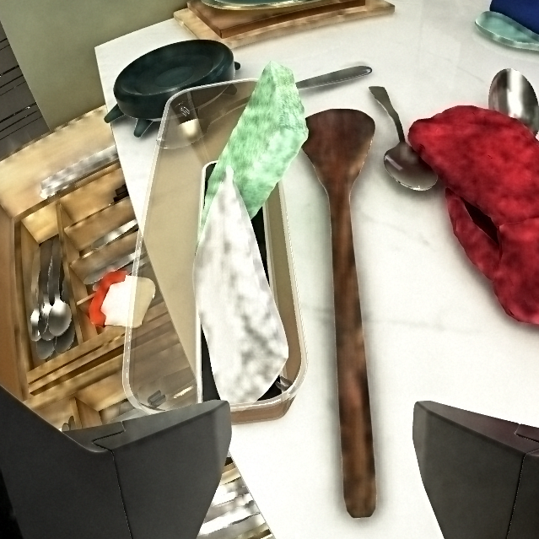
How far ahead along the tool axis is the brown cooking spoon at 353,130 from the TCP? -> ~0.226 m.
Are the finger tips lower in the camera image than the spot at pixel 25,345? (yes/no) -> Yes.
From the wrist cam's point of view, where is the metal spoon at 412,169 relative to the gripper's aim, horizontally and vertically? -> Right 0.066 m / up 0.108 m.
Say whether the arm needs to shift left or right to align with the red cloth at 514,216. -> Right.
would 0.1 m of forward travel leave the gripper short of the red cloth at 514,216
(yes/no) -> Yes.
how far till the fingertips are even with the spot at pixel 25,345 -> ~0.275 m.
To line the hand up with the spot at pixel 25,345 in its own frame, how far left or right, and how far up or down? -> Left 0.341 m / down 0.056 m.
